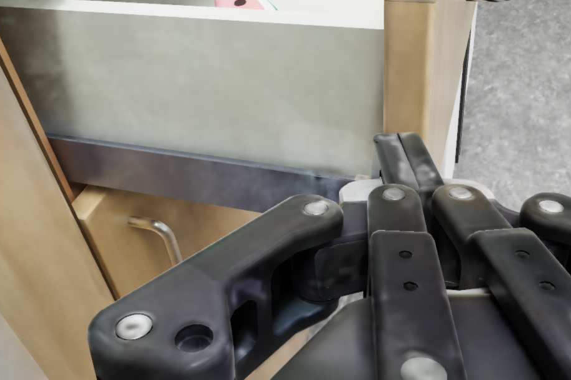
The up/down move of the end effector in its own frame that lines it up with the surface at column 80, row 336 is 18.8 cm down.
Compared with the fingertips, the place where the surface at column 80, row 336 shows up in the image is lower.
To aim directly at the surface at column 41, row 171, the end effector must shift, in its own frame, down.
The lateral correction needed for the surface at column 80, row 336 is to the left.
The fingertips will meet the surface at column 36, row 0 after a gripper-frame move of 17.1 cm left, 1.9 cm up and 16.5 cm forward.
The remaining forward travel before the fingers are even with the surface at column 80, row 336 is 12.9 cm.
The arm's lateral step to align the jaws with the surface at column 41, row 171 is 17.4 cm left.
